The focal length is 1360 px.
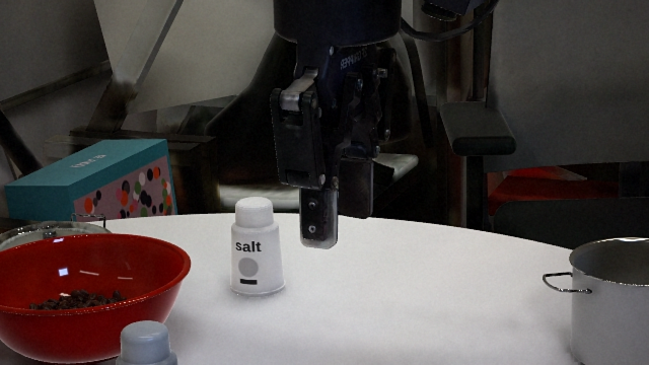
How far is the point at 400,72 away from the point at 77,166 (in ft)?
2.32

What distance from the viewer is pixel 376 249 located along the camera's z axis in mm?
1166

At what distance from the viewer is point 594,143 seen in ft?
7.07

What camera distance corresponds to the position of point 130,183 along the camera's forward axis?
1.90 metres

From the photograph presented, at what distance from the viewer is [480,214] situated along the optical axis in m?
2.07

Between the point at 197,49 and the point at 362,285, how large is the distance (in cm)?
142.6

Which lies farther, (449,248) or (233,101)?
(233,101)

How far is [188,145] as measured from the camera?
2.14 m

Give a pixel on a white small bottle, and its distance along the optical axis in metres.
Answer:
(261,272), 1.065 metres

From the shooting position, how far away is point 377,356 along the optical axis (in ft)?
3.13

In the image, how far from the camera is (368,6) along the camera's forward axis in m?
0.76

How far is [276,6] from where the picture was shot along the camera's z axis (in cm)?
78.1

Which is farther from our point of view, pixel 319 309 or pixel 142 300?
pixel 319 309

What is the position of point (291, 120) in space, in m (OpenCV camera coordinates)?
(-0.018, -0.035, 0.759)

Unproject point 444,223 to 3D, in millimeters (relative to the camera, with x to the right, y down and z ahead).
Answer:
(249, 85, 2807)

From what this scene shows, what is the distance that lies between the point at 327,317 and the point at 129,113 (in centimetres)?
141.0

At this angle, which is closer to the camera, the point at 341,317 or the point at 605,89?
the point at 341,317

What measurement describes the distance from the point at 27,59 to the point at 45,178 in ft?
2.83
